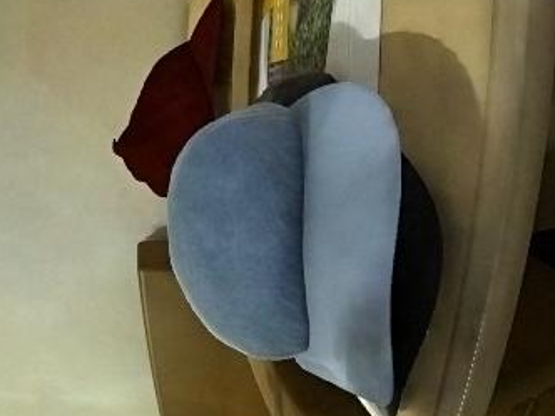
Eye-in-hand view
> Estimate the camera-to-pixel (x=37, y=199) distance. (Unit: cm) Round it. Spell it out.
Ninety-seven centimetres.
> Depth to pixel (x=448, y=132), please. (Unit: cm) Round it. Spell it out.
Nineteen centimetres.
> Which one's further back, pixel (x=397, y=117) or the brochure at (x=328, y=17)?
The brochure at (x=328, y=17).
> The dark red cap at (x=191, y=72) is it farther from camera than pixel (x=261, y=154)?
Yes.
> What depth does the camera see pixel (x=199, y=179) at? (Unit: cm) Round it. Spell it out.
Twenty-four centimetres.
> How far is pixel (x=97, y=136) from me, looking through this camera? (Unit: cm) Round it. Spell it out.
Ninety-seven centimetres.
